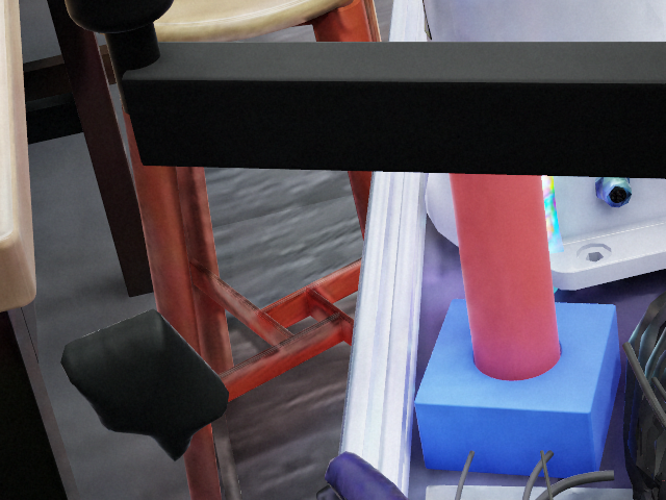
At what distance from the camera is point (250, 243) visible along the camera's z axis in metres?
2.567

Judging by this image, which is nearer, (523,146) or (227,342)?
(523,146)

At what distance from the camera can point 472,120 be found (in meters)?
0.380

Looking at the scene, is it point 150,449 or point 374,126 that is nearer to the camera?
point 374,126

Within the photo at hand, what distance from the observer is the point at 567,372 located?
0.722m

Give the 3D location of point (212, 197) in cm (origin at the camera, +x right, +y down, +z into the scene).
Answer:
(-19.0, -8.3, 270.2)

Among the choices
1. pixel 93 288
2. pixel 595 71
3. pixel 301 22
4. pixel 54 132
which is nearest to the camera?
pixel 595 71

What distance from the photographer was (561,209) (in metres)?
0.814

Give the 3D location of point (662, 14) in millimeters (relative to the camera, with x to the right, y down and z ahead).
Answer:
(153, -109, 793)

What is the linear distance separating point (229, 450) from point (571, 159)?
1.815m

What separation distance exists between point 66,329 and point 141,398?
6.739 ft

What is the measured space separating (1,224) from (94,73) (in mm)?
1567

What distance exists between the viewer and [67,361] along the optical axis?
430 mm

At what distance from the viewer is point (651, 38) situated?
2.585 ft

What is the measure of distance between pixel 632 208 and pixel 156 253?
3.382ft

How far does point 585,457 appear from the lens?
0.713 meters

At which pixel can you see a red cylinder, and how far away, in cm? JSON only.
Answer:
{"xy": [515, 324], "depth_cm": 70.8}

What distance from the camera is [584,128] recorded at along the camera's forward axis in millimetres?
372
